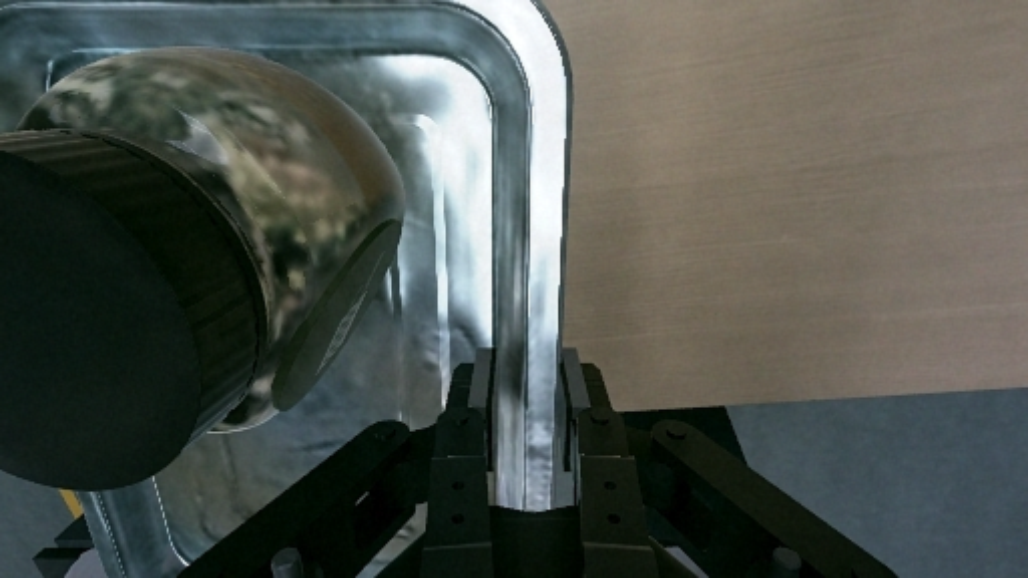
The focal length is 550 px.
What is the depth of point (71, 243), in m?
0.083
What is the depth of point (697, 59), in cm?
29.5
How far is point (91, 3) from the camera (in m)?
0.149
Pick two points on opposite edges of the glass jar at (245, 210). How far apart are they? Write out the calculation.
Physical span ≈ 8.0 cm
Opposite edges: (142, 50), (338, 354)
Span in the image = √((338 - 142)² + (354 - 50)²) = 362 px
